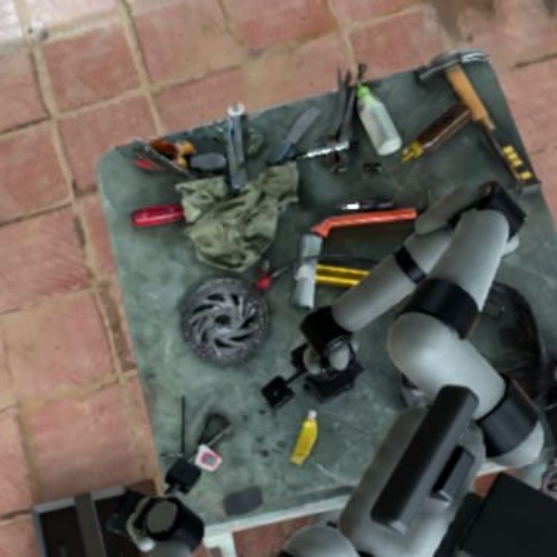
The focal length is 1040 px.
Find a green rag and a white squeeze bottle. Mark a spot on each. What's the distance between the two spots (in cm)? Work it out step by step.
Green rag: pixel (254, 211), depth ≈ 189.1 cm
White squeeze bottle: pixel (377, 125), depth ≈ 192.8 cm
Gap in the image plane ≈ 28.4 cm
Depth gap = 192.8 − 189.1 = 3.7 cm
Total distance = √(gap in the image plane² + depth gap²) = √(28.4² + 3.7²) = 28.6 cm
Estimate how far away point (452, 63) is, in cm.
196.5
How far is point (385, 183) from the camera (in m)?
1.935
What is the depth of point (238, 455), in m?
1.786
